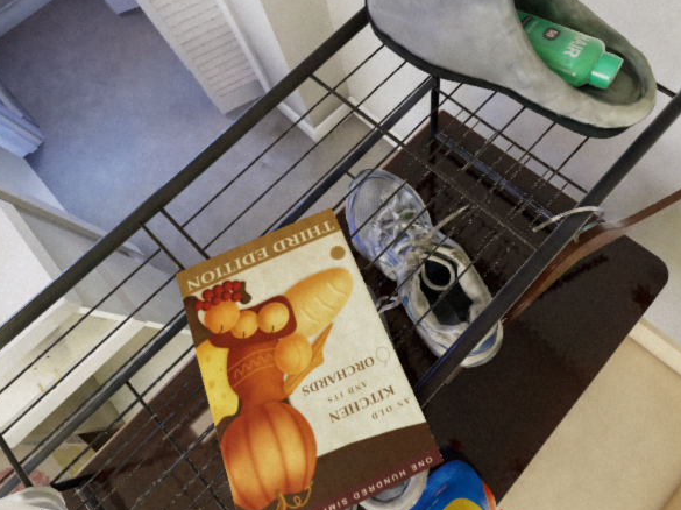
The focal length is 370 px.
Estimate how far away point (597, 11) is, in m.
0.626
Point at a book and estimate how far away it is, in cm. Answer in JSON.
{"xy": [270, 320], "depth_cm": 27.1}
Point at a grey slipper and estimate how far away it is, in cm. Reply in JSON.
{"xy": [441, 16], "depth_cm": 29.8}
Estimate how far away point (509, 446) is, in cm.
54.0
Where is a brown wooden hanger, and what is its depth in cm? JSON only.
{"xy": [564, 260], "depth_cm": 36.9}
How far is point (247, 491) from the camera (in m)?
0.237
